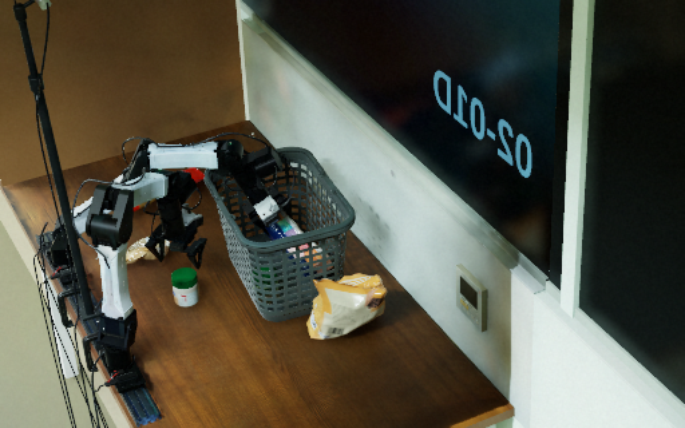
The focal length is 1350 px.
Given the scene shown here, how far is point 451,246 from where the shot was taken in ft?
10.56

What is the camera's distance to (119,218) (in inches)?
122.09

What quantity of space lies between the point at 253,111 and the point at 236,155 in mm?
857

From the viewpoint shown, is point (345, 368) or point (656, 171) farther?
point (345, 368)

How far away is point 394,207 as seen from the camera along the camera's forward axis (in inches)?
136.90

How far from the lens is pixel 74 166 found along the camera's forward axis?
13.744 feet

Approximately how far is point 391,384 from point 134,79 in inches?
56.05

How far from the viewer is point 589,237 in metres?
2.69

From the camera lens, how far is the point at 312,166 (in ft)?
11.81

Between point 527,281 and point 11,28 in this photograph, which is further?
point 11,28

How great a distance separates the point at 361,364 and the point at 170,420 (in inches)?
19.11

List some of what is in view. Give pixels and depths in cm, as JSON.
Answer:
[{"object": "green lidded jar", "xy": [189, 294], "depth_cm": 351.8}, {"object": "grey plastic basket", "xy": [295, 290], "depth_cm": 353.3}]

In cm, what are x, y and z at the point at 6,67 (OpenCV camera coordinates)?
(-97.5, -42.5, 391.8)

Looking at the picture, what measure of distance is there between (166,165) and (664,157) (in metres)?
1.52

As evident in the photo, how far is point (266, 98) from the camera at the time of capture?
4165mm

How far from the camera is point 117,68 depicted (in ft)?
13.39

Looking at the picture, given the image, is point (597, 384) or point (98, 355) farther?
point (98, 355)

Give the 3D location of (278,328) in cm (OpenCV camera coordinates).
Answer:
(-16.2, 29.2, 344.7)
